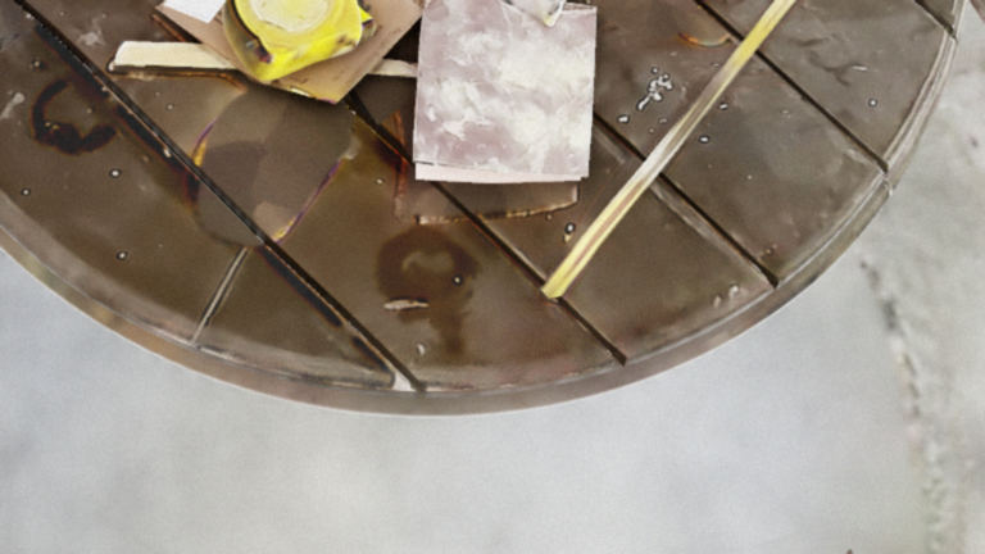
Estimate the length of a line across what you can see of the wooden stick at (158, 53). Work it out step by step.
True size ≈ 6.5 cm
Opposite edges: (116, 52), (220, 56)
Size in pixels = √((220 - 116)² + (56 - 52)²) = 104 px
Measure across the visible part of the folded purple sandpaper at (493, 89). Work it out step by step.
True size ≈ 11.2 cm
Opposite edges: (417, 86), (592, 95)
Size in pixels = √((592 - 417)² + (95 - 86)²) = 175 px
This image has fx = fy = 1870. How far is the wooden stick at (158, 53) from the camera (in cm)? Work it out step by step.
Depth = focal length · true size / size in pixels = 1870 · 6.5 / 104 = 116.9 cm
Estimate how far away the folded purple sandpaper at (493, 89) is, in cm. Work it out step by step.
Depth = focal length · true size / size in pixels = 1870 · 11.2 / 175 = 119.7 cm
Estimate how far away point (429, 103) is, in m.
1.151
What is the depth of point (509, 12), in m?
1.195
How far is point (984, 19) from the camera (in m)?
1.615
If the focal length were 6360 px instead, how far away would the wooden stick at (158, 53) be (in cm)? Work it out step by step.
Depth = focal length · true size / size in pixels = 6360 · 6.5 / 104 = 397.5 cm
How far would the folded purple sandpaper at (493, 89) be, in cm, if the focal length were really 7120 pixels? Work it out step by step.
Depth = focal length · true size / size in pixels = 7120 · 11.2 / 175 = 455.7 cm
